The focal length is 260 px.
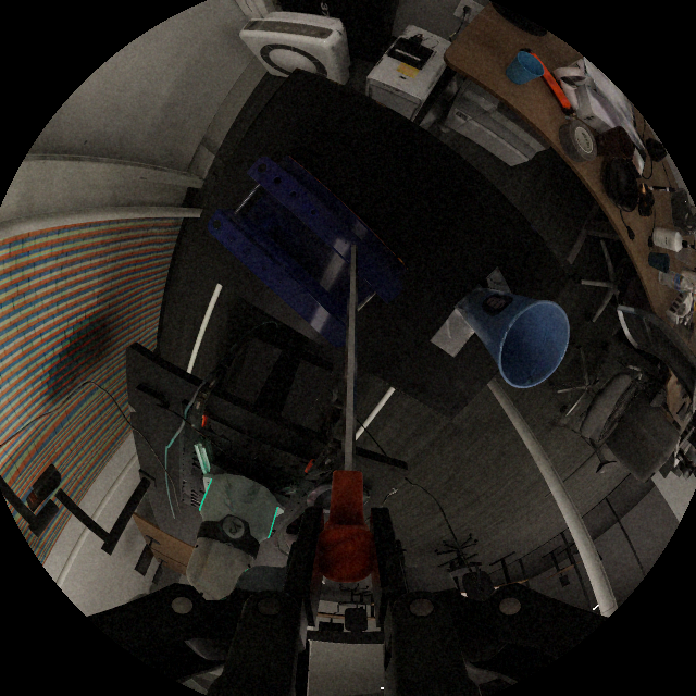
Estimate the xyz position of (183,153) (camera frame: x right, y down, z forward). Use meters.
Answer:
(-0.843, -0.993, 0.866)

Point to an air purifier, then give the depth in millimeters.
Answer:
[335,65], 590 millimeters

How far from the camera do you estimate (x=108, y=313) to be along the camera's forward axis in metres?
0.79

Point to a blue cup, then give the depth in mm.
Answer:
[501, 320], 210 mm

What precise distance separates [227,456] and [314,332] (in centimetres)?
31.9

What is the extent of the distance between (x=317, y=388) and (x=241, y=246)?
1029mm

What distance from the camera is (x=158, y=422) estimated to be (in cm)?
43.4

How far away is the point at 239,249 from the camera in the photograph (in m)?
0.22

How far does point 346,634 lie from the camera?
0.29 meters

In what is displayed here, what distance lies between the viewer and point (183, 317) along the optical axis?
1.38 metres

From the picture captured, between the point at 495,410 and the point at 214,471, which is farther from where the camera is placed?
the point at 495,410

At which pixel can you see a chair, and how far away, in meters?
(609, 406), 0.987 meters

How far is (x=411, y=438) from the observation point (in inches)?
67.82

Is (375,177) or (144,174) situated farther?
(144,174)

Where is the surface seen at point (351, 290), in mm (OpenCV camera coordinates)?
(2, -31, 139)

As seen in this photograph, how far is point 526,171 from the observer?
933mm

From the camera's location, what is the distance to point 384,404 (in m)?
1.59

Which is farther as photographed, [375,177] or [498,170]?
[498,170]

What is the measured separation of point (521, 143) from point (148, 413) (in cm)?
164.8

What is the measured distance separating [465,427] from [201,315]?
1.92m
